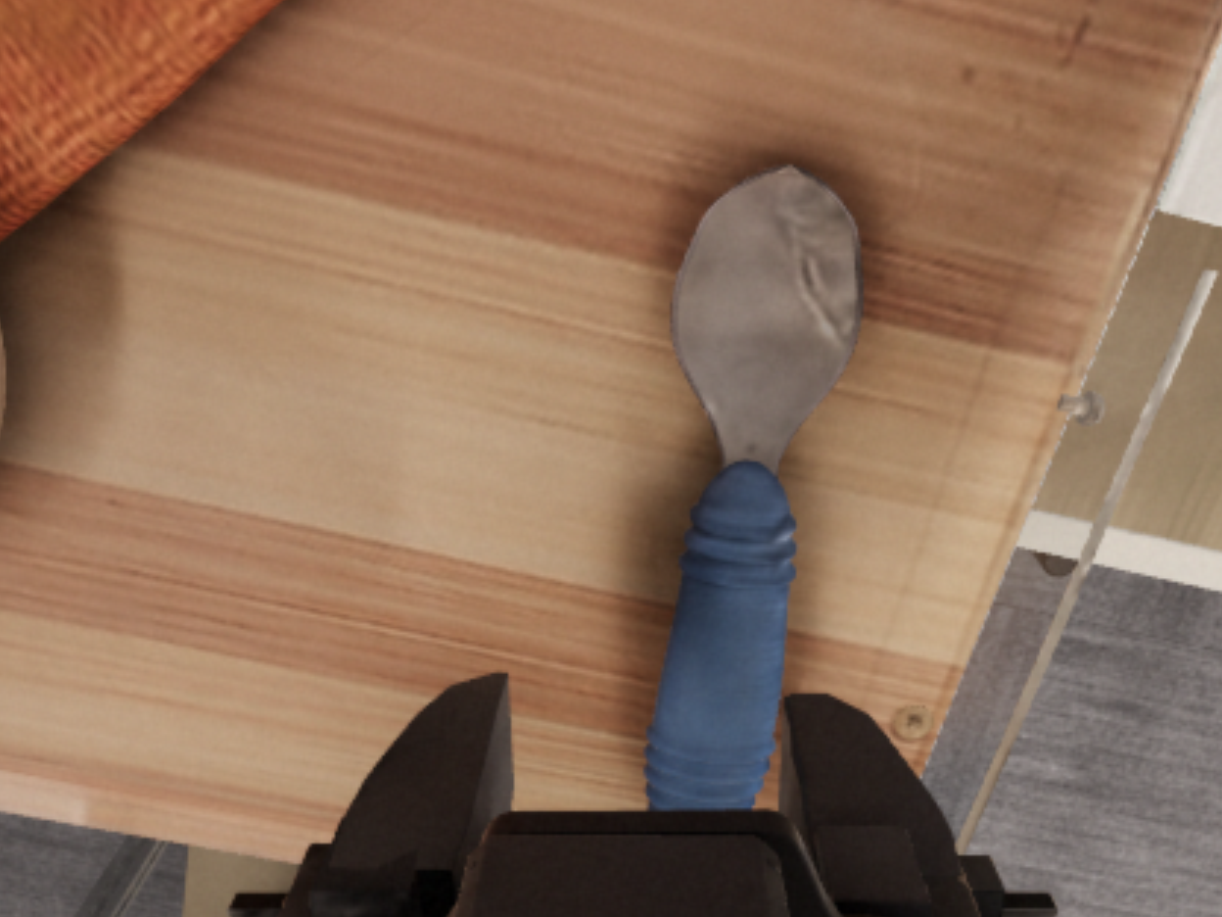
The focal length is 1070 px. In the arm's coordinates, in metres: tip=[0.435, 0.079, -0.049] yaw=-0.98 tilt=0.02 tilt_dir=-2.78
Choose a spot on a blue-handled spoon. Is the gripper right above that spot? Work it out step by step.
Blue-handled spoon: at (706, 748)
Where the gripper would land: (645, 624)
Error right in the picture ≈ 0.010 m
Error up in the picture ≈ -0.017 m
Picture right, in the arm's axes = (cos(yaw), sin(yaw)) = (cos(-0.98), sin(-0.98)) = (0.557, -0.830)
Picture up, in the arm's axes = (-sin(yaw), cos(yaw)) = (0.830, 0.557)
Move = error right * picture right + error up * picture up = 0.010 * (0.557, -0.830) + (-0.017) * (0.830, 0.557) = (-0.009, -0.018) m
Goal = tip + move = (0.435, 0.079) + (-0.009, -0.018) = (0.426, 0.061) m
Length of the move = sqrt((-0.009)^2 + (-0.018)^2) = 0.02012 m
Lined up (within 0.02 m)? 0.02012 >= 0.02, so no
